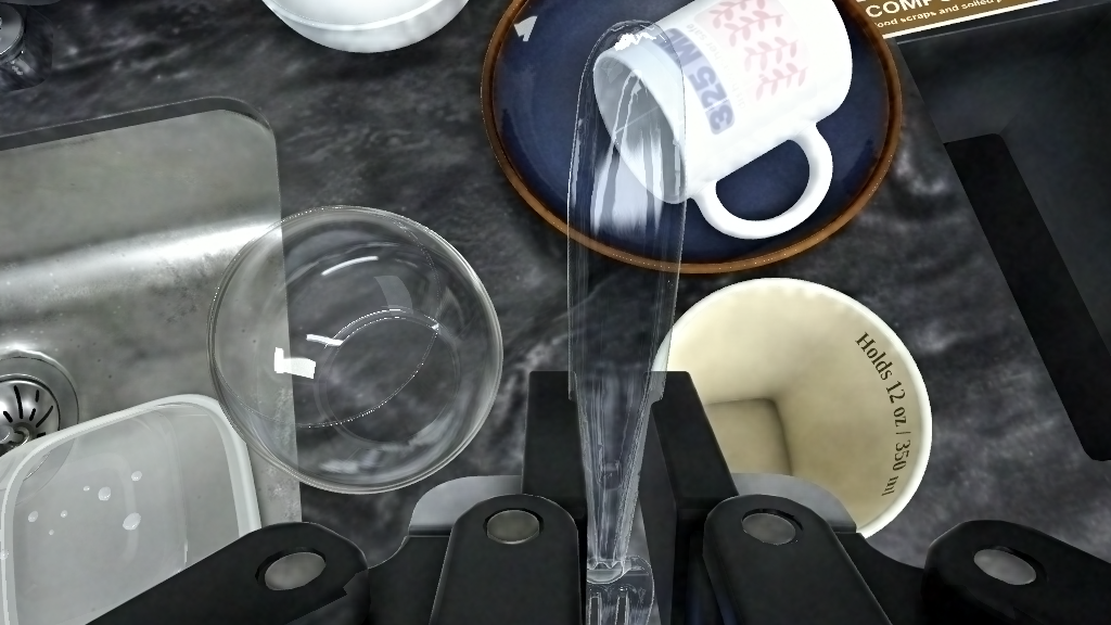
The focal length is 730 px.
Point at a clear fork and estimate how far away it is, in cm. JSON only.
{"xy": [622, 256], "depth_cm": 8.0}
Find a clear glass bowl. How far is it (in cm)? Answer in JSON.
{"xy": [349, 406], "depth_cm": 35.7}
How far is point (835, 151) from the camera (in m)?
0.387
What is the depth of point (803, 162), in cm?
38.7
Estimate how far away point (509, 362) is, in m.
0.365
